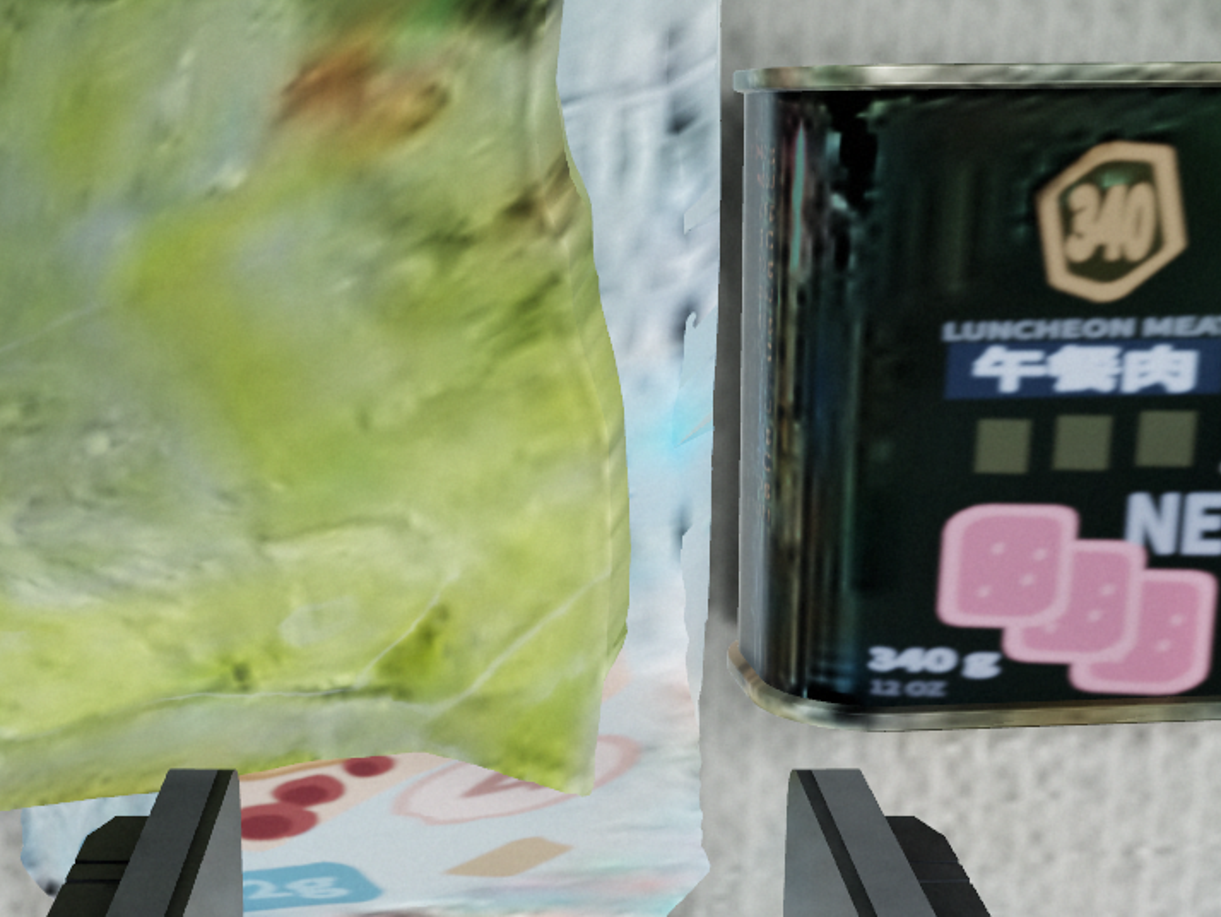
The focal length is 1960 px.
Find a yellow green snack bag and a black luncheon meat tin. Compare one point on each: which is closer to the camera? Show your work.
Yellow green snack bag: pixel (188, 289), depth: about 22.3 cm
Black luncheon meat tin: pixel (1001, 341), depth: about 26.9 cm
Compare the depths: 22.3 < 26.9
Answer: yellow green snack bag
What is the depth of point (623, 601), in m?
0.27
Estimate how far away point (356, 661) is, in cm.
25.7
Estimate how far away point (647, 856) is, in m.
0.31
